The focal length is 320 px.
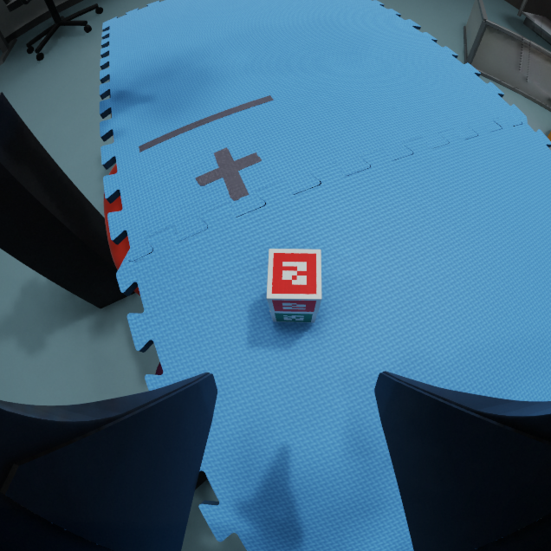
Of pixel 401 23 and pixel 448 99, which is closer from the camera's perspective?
pixel 448 99

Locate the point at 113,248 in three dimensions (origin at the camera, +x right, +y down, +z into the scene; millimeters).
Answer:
(-215, -34, 381)

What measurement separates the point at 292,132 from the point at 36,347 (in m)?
0.938

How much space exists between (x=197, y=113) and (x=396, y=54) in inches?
12.59

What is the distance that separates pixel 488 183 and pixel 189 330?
33.9cm

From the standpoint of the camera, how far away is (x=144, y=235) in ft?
0.929

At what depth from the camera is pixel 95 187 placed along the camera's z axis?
0.940 metres

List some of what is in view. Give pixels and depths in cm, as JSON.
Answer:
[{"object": "red cube", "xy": [299, 293], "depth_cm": 18.7}]

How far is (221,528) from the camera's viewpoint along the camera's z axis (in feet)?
0.617

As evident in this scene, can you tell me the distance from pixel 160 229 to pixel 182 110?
0.173m

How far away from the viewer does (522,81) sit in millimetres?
988

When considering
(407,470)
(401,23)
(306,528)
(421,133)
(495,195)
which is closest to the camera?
(407,470)

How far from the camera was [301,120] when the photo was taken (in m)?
0.326

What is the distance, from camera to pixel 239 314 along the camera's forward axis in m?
0.250

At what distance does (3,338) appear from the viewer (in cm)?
76.8

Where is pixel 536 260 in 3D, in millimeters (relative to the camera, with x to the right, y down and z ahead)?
(268, -13, 248)

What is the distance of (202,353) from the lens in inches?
9.47

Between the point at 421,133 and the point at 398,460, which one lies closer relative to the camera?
the point at 398,460
